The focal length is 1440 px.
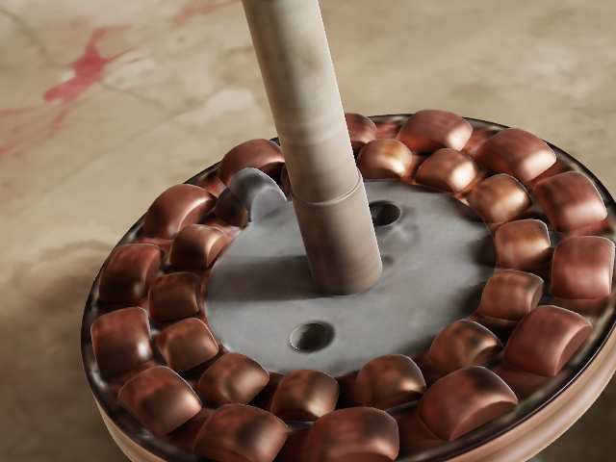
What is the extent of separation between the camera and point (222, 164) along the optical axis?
379mm

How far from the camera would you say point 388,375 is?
301mm

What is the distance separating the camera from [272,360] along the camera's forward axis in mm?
320

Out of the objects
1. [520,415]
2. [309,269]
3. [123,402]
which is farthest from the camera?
[309,269]

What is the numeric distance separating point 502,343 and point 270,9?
87 mm

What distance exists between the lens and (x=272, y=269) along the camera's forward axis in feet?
1.13

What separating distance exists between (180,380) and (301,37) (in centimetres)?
8.0

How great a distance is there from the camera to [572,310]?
313mm

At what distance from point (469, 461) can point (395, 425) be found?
1.7cm

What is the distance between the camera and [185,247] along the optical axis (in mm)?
353

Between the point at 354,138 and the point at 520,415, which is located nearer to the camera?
the point at 520,415

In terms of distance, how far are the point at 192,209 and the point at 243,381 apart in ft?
0.22

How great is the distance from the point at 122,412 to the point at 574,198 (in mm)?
114

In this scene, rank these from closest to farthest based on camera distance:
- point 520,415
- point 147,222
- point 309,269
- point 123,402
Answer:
point 520,415
point 123,402
point 309,269
point 147,222

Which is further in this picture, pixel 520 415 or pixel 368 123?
pixel 368 123

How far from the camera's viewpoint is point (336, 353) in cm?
31.8

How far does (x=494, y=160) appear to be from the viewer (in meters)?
0.36

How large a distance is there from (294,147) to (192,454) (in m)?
0.07

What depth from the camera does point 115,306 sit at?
347mm

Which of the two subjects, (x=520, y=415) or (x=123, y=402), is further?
(x=123, y=402)

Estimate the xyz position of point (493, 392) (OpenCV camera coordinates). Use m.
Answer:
(0.038, 0.033, 0.292)

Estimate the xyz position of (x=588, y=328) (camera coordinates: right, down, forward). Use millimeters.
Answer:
(59, 21, 305)

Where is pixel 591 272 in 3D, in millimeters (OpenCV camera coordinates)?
(62, 9, 314)
